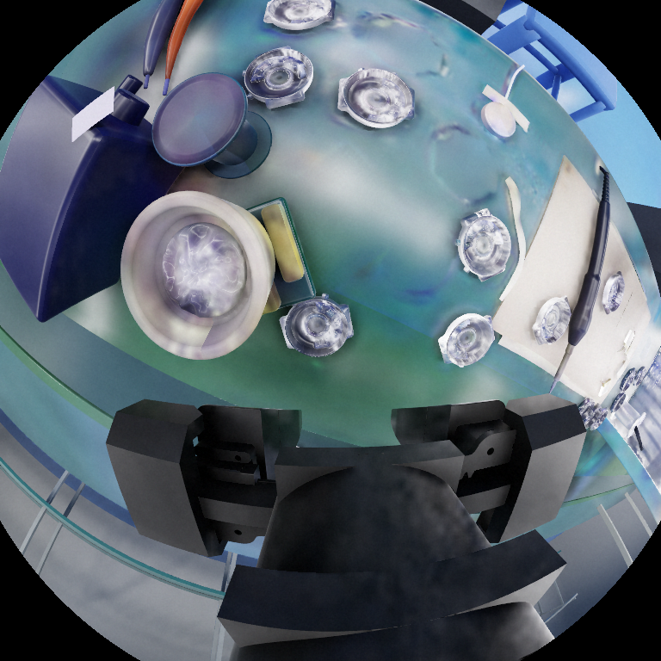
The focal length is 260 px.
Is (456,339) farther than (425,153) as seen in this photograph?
Yes

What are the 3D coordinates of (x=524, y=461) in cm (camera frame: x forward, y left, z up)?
(6.3, -6.5, -4.4)

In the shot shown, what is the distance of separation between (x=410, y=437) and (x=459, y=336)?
104mm

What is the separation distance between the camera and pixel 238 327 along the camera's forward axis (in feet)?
0.399

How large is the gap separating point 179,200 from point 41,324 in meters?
0.320

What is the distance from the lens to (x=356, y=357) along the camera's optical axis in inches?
8.09

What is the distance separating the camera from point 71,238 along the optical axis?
0.082 metres

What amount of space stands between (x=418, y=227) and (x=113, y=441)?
0.200m

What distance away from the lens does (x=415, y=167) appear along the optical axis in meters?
0.145

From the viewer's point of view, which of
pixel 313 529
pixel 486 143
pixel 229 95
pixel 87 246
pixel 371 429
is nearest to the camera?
pixel 313 529

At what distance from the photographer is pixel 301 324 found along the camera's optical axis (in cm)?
18.9

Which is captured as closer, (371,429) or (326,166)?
(326,166)

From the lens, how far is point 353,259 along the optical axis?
0.173m

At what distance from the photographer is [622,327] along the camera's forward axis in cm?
19.9

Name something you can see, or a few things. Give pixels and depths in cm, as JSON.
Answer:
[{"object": "round beige pot", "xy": [191, 247], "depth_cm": 11.9}, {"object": "solder spool", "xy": [194, 120], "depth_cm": 8.1}, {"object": "dark soldering iron", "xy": [574, 334], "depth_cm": 17.9}]

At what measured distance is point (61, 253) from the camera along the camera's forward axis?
0.080 meters

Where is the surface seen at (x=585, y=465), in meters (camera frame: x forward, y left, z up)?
(0.359, -0.621, -0.328)

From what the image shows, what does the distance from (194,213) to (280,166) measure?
0.068m
